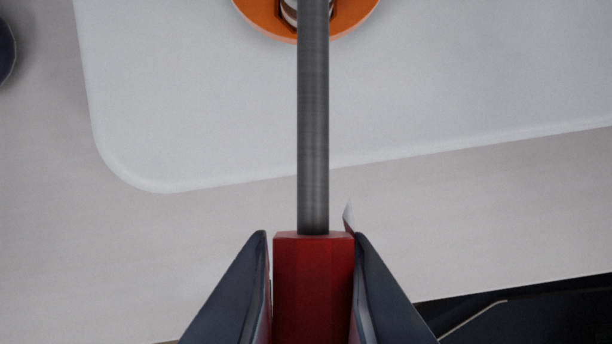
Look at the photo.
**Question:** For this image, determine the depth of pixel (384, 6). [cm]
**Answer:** 25.5 cm

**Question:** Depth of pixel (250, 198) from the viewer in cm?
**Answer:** 31.1 cm

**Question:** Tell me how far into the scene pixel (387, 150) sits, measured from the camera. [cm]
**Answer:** 25.4 cm

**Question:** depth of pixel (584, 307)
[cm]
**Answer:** 90.7 cm

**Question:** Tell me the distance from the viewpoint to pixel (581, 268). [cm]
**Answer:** 31.3 cm

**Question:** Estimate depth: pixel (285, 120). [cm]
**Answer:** 25.4 cm

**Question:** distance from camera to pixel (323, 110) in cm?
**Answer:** 10.9 cm

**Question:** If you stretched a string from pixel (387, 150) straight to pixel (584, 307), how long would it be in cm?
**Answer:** 75.1 cm

